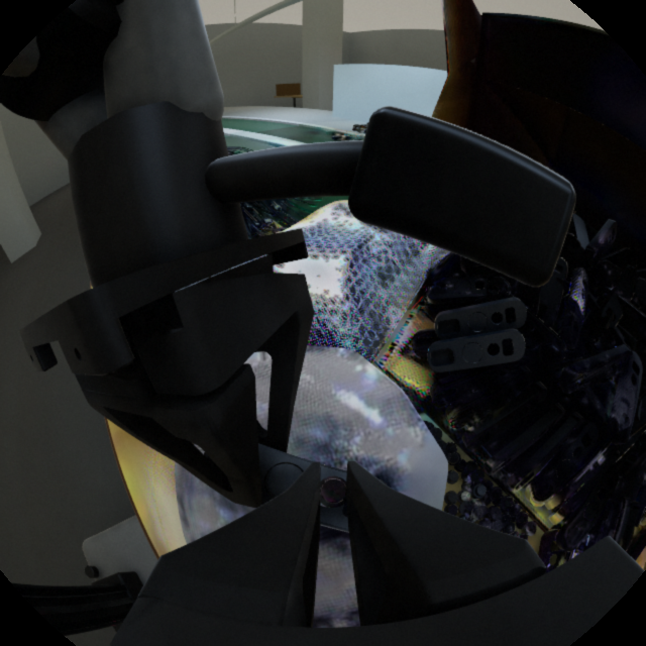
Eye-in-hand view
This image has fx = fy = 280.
The distance between the lens and the dark housing at (453, 353) is 22.7 cm.
The distance between the camera and pixel (575, 144) comes out to 33.0 cm.
From where the picture was taken, pixel (31, 415) is about 82.8 cm away.
